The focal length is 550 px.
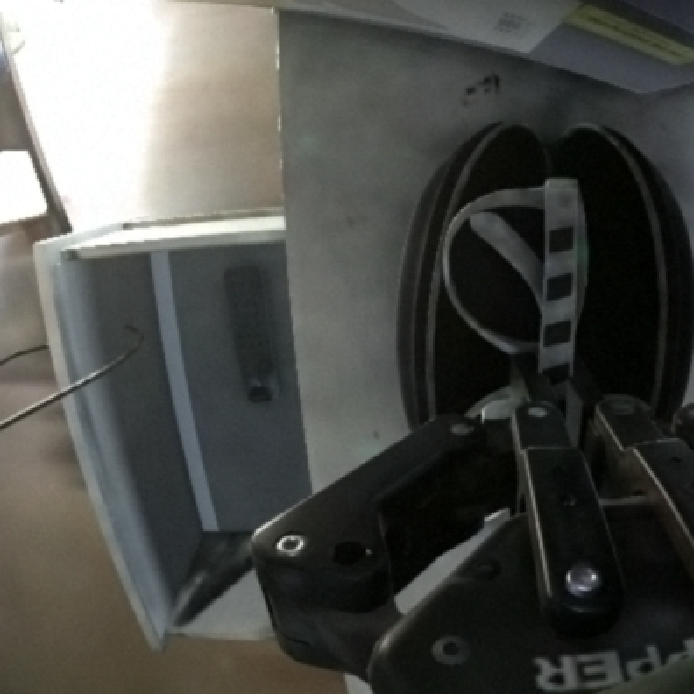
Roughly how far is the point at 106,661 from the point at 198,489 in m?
0.79

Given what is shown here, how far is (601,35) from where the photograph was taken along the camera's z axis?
13.0 centimetres

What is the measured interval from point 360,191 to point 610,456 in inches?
5.92

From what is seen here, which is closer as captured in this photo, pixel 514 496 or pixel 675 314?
pixel 514 496

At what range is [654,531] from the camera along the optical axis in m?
0.08

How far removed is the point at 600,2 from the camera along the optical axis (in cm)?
10.5

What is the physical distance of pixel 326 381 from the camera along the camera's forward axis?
9.61 inches

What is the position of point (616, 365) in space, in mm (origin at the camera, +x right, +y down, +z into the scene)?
(112, 8, 212)

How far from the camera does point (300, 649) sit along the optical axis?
0.291ft

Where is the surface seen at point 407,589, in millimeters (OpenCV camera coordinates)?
(30, 133, 281)

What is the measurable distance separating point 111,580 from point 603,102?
123.9 centimetres

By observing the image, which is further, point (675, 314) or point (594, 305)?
point (594, 305)

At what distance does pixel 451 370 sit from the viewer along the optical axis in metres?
0.23

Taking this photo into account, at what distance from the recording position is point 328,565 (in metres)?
0.08

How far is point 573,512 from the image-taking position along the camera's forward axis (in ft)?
0.26

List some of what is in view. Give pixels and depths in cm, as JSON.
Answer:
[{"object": "long remote control", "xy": [244, 314], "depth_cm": 70.4}, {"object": "white sunglasses", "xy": [507, 254], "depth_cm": 14.9}]

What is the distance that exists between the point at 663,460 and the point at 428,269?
0.317 ft
